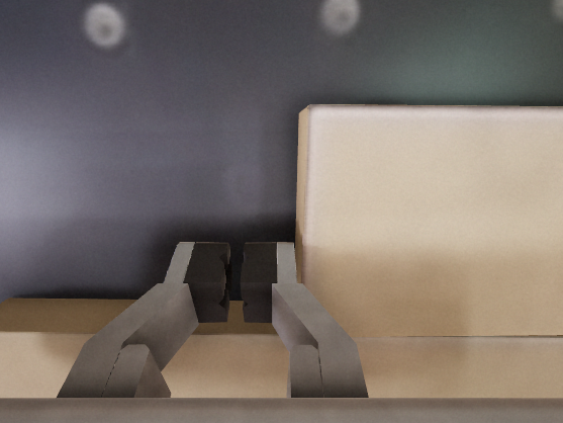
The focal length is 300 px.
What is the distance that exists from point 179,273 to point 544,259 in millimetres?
107

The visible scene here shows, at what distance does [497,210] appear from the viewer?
88 millimetres

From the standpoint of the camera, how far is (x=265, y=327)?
0.098 metres

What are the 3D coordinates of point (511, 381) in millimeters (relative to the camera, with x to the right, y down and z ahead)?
(79, 58, 103)

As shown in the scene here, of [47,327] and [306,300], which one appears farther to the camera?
[47,327]

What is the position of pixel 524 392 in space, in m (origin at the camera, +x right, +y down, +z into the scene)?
(0.084, 0.063, 0.105)

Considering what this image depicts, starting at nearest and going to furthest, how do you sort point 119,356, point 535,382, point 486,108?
point 119,356 < point 486,108 < point 535,382

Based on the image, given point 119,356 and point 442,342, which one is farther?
point 442,342

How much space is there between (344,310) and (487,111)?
68 millimetres

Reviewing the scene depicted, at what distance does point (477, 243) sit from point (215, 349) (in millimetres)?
87

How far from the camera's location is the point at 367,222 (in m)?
0.087

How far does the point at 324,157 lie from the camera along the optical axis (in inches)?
3.24

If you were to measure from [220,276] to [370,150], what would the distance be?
52mm

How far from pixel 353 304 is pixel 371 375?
29 millimetres

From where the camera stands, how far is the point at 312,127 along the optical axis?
80 millimetres

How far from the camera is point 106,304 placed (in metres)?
0.108

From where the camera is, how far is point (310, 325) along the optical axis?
0.210 ft

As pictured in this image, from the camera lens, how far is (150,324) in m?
0.065

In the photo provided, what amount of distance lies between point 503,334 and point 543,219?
39 mm

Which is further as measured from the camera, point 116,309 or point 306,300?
point 116,309

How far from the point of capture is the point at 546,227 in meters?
0.090

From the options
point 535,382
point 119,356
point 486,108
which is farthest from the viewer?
point 535,382

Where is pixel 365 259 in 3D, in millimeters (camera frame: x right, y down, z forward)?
(25, 14, 90)
